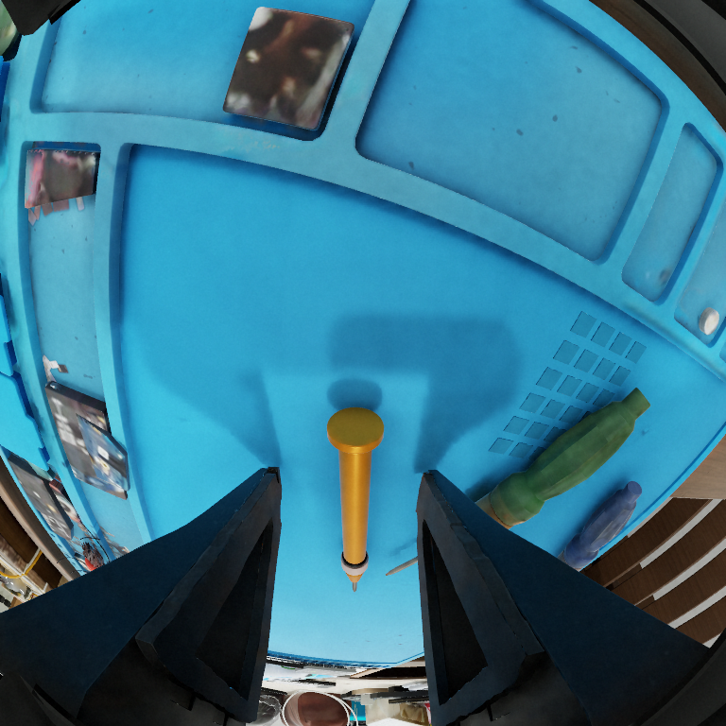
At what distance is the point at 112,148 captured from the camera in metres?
0.05

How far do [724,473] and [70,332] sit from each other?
36.6 centimetres

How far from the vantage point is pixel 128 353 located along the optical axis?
78mm

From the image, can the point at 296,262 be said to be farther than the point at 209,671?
Yes

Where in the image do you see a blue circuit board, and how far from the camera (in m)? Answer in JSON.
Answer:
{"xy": [115, 466], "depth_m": 0.095}

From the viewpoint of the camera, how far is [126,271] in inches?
2.62

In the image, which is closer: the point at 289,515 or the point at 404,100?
the point at 404,100

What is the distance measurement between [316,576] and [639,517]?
0.16 meters

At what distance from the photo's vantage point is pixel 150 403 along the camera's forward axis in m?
0.09

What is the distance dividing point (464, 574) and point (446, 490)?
0.03 meters

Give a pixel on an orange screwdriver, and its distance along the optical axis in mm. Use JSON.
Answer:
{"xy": [344, 425], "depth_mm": 80}

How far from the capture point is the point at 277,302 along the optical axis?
0.07m

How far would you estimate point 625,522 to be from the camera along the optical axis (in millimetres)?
102

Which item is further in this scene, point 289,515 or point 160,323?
point 289,515

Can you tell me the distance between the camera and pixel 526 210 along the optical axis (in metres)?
0.06

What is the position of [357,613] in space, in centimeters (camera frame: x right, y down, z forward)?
(-0.3, 14.8, 17.5)

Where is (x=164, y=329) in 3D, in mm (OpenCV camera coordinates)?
(-47, -8, 75)

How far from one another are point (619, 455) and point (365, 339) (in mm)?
99

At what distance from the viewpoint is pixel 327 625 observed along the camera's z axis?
19.3 cm
